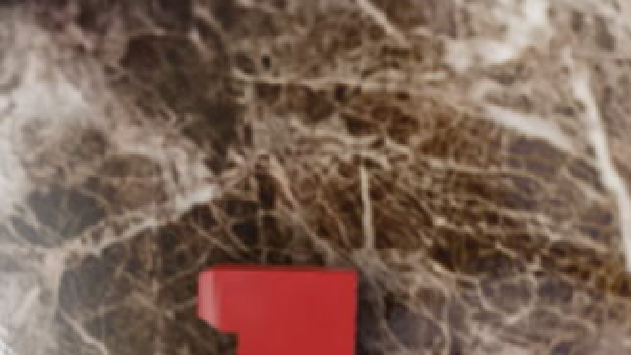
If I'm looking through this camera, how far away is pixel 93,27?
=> 4.6 inches
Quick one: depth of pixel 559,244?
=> 4.5 inches
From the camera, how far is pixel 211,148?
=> 4.6 inches
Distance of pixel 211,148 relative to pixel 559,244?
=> 3.0 inches
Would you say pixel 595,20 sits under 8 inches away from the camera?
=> yes
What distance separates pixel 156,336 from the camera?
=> 4.6 inches
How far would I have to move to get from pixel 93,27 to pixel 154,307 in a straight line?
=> 2.4 inches
